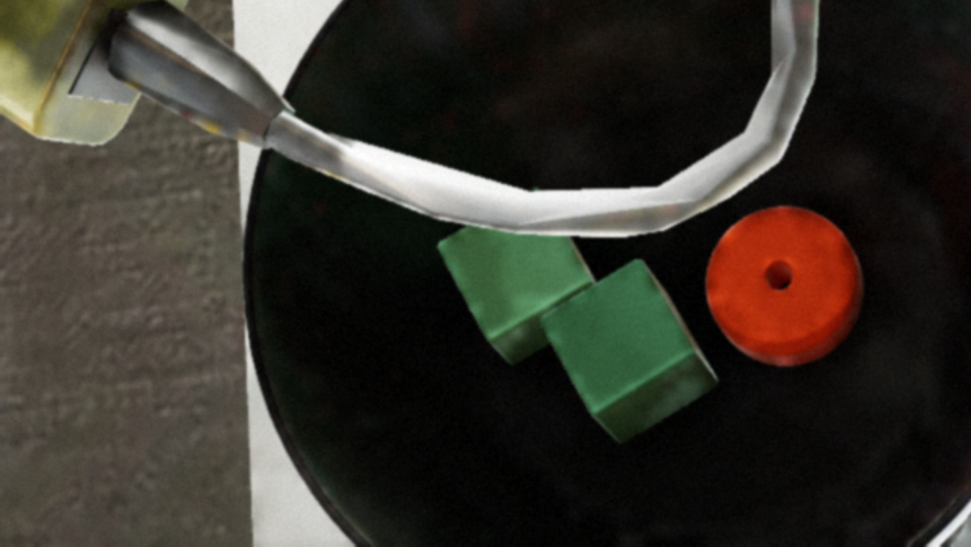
the red wheel width estimate:
3.4 cm.
depth at the green cube near (613, 352):
60.4 cm.
the green cube near (613, 352) width:
2.7 cm.
